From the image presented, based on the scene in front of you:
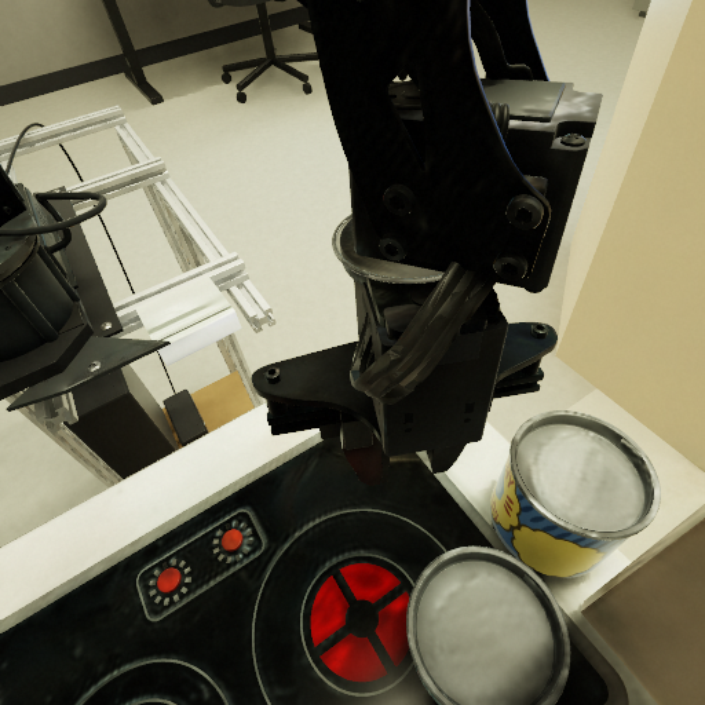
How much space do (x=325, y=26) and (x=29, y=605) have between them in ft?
0.983

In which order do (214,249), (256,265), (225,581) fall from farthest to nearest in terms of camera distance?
(256,265)
(214,249)
(225,581)

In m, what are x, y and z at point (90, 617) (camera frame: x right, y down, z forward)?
(-0.135, 0.136, 0.233)

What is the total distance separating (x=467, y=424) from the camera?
12.1cm

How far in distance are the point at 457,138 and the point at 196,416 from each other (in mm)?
1004

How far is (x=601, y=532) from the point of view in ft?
0.611

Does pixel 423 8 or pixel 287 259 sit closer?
pixel 423 8

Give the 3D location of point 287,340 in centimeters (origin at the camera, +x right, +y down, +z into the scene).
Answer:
(-18.7, -3.3, 129.2)

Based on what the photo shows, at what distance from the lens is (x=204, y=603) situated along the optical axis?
0.761 ft

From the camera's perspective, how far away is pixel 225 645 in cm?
21.9

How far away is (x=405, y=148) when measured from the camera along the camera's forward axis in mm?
81

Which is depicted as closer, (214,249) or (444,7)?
(444,7)

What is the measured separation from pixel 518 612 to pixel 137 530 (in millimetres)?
210

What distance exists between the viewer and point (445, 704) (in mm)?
173

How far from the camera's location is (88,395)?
767mm

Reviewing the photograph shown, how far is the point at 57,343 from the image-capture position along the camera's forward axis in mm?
326

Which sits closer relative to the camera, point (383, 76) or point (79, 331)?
point (383, 76)

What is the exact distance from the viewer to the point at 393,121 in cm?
7.9

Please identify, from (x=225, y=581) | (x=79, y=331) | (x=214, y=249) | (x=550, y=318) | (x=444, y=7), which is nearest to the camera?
(x=444, y=7)

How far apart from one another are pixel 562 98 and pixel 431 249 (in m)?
0.037

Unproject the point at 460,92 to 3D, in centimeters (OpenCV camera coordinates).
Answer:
(1.7, -4.1, 7.1)

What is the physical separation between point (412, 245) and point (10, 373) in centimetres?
32.9

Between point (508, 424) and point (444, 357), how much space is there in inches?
40.38
